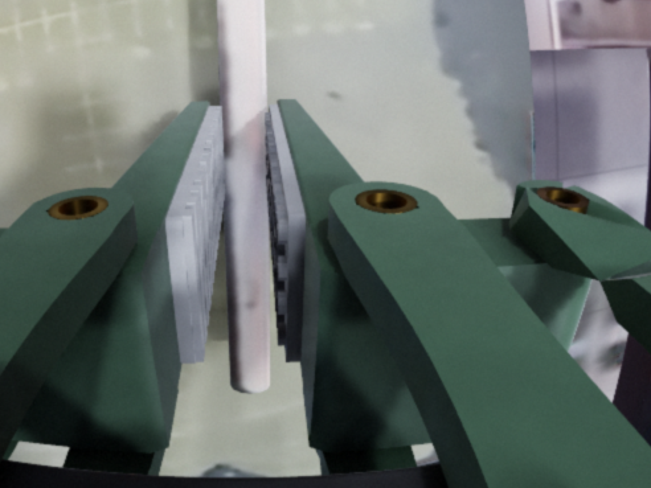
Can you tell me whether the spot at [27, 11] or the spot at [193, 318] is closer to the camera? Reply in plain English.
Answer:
the spot at [193, 318]
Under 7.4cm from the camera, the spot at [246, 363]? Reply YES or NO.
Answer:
NO
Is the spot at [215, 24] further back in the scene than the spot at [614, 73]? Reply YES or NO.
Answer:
NO
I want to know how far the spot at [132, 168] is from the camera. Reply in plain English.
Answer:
Roughly 6.9cm.
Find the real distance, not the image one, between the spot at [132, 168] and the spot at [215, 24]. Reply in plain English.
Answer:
Best guess: 10.0cm.
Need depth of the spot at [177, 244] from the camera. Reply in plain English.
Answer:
5.8cm from the camera.
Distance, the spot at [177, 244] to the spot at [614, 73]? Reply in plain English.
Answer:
It's about 145.1cm.
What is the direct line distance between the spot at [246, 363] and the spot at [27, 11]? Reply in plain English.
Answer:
Roughly 13.3cm.
